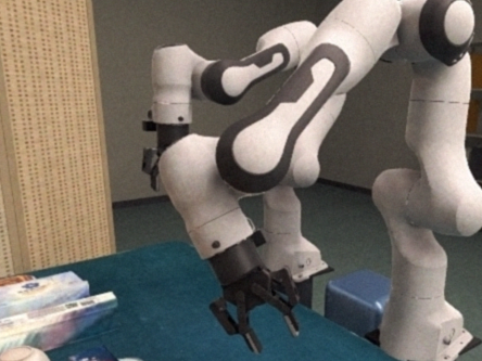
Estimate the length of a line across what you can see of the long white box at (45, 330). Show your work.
Actual size ≈ 8.6 cm
Edge pixels: (40, 309), (50, 348)
Apparent size = √((50 − 40)² + (348 − 309)²) = 40 px
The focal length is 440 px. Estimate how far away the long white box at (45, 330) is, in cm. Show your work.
Depth = focal length × actual size ÷ apparent size = 440 × 8.6 ÷ 40 = 94.6 cm
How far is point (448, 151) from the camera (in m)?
0.814
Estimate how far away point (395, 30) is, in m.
0.735
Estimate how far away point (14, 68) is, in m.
1.467
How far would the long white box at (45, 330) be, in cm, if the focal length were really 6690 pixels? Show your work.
Depth = focal length × actual size ÷ apparent size = 6690 × 8.6 ÷ 40 = 1438.3 cm
